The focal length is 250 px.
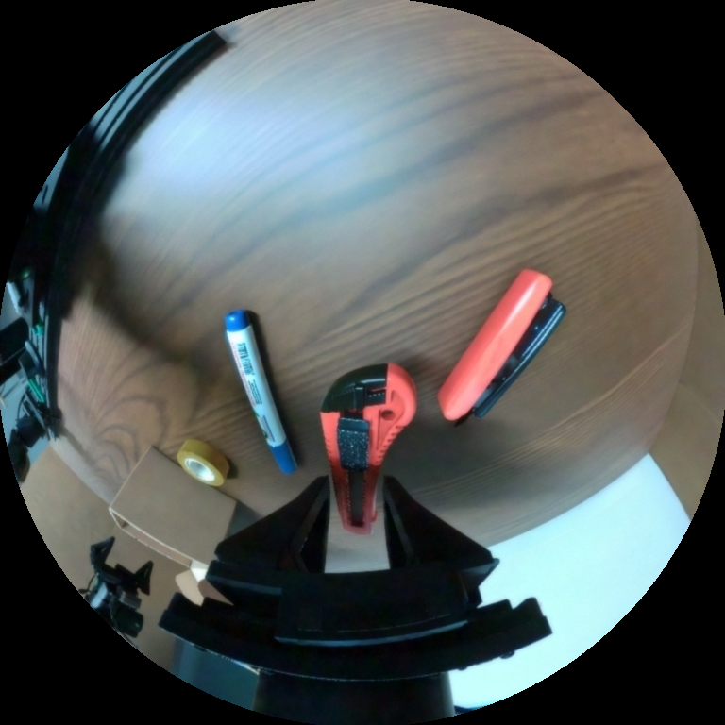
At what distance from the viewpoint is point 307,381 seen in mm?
162

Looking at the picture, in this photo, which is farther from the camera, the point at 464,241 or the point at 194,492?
the point at 194,492

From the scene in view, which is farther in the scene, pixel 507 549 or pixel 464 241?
pixel 507 549

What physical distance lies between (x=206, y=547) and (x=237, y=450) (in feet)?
0.45

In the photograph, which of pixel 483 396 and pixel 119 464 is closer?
pixel 483 396

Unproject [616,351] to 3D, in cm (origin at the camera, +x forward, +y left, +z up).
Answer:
(14.3, -22.8, 1.0)

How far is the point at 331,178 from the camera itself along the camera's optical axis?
3.94 inches

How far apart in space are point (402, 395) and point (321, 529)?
80 millimetres

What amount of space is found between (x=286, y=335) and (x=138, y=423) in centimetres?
23.3

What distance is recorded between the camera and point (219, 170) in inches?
3.65

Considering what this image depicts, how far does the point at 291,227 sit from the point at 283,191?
20 mm

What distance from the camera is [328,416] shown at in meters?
0.10

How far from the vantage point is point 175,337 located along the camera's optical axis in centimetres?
14.6

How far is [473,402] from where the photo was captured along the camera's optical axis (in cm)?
14.1

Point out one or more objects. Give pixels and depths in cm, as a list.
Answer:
- blue capped marker (261, 405): 15.3 cm
- red box cutter (359, 466): 11.0 cm
- yellow tape roll (202, 469): 21.3 cm
- stapler (516, 337): 12.0 cm

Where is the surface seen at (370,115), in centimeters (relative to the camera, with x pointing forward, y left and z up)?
(8.1, -0.4, 12.1)

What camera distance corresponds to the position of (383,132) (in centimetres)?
8.6

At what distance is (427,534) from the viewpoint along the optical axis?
0.209 feet
